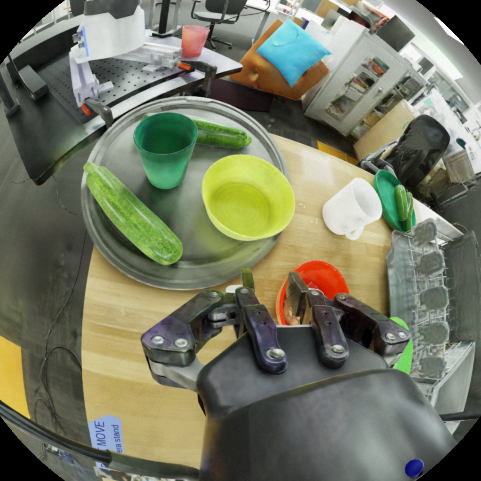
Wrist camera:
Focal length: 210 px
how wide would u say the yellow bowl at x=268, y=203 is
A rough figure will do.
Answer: 12 cm
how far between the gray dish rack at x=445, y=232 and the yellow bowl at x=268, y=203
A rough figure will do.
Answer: 50 cm
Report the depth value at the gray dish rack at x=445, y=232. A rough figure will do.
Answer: 35 cm
